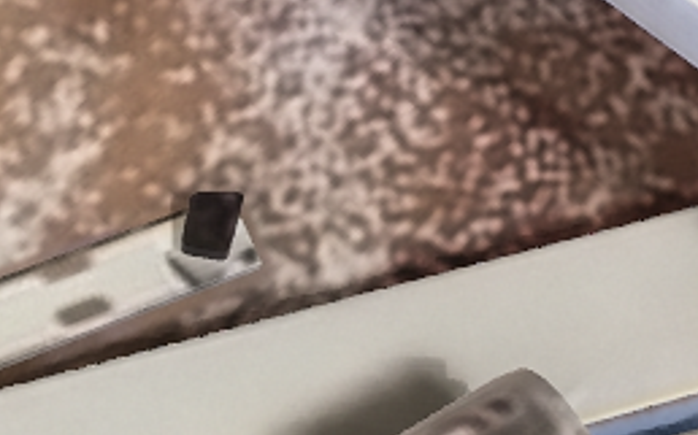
Judging from the image, how far is the small black block at column 206, row 241 from the short slotted strip at column 22, row 322? Give it in cm.
Approx. 3.7 centimeters
Find the distance between the point at column 171, row 47 and the camera. Give it in cm.
Approx. 35.5 centimeters
For the log: distance between the point at column 242, row 376 and the point at column 569, row 374? Give it in cm.
Approx. 6.2 centimeters
